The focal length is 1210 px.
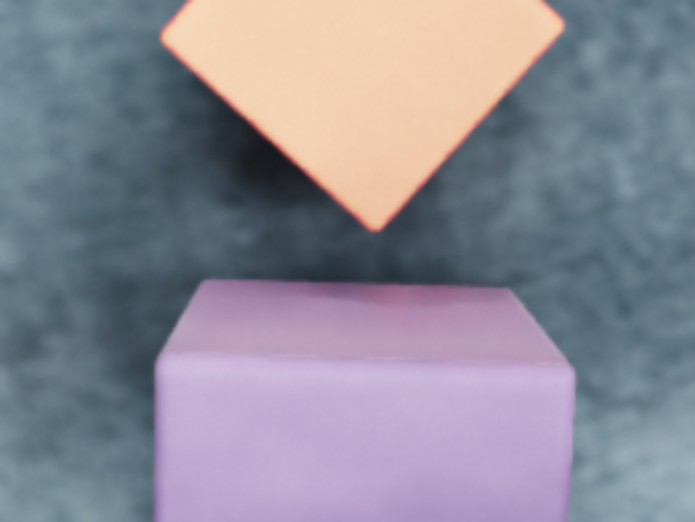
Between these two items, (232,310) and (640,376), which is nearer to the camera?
(232,310)

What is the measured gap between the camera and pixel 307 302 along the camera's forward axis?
0.175 metres

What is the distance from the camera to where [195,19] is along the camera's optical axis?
0.498 feet

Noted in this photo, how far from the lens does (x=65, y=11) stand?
18.6cm

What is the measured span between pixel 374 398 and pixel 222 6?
0.172ft

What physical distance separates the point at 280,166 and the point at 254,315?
3.4 centimetres

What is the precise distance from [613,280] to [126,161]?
8.0 centimetres

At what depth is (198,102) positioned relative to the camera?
18.8cm

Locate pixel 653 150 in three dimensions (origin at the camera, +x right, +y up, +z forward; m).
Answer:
(0.048, 0.017, 0.191)

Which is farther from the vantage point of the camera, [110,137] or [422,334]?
[110,137]

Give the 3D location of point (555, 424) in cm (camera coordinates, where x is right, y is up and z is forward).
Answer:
(2.5, -1.9, 14.4)

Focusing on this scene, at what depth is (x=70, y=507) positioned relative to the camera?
0.199m

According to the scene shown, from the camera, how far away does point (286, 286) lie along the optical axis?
0.187 meters

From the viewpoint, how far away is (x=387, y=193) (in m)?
0.156

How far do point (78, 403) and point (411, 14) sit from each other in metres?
0.086

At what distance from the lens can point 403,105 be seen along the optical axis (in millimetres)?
154

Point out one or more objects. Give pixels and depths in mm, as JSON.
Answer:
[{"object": "cube", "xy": [374, 70], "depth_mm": 153}]
